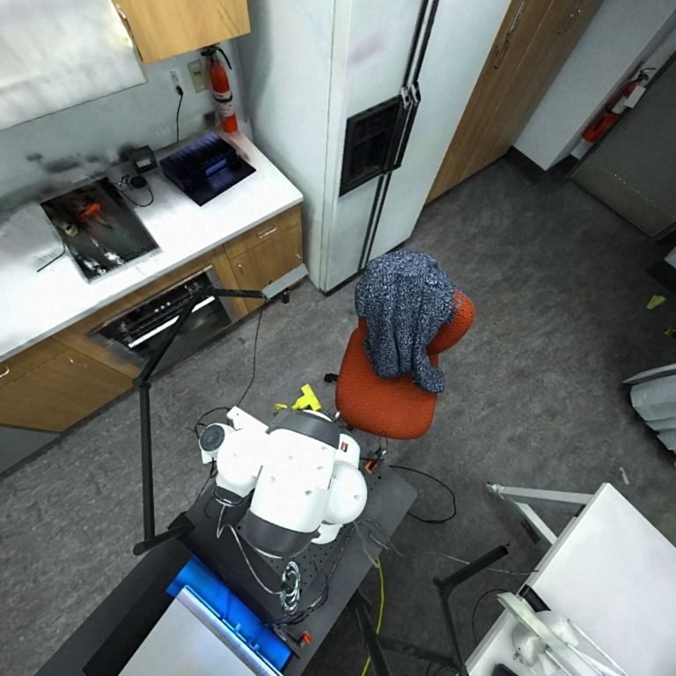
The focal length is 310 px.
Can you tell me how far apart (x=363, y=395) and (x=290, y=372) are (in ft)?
2.237

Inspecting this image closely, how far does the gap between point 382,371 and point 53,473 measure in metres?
1.913

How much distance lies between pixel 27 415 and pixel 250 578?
4.274ft

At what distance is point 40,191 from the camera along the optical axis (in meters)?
1.368

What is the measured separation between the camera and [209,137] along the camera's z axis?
4.846 feet

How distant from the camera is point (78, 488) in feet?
5.635

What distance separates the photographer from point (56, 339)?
1233 millimetres

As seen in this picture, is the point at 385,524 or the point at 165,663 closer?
the point at 165,663

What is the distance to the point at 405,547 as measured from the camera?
1.741m

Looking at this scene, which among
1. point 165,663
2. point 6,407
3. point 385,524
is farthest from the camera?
point 6,407

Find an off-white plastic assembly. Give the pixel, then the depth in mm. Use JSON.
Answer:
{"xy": [545, 642], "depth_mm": 913}

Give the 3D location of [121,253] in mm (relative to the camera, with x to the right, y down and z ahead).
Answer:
(-905, -351, 1297)

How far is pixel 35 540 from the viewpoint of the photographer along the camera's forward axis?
5.295ft

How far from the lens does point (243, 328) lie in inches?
85.02

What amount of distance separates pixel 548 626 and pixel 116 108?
8.103 ft

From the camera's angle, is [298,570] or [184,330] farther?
[184,330]

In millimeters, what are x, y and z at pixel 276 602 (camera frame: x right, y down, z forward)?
(-196, 848, 996)

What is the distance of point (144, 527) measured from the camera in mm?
842

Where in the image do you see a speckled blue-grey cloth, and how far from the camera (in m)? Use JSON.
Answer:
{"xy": [395, 291], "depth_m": 1.223}
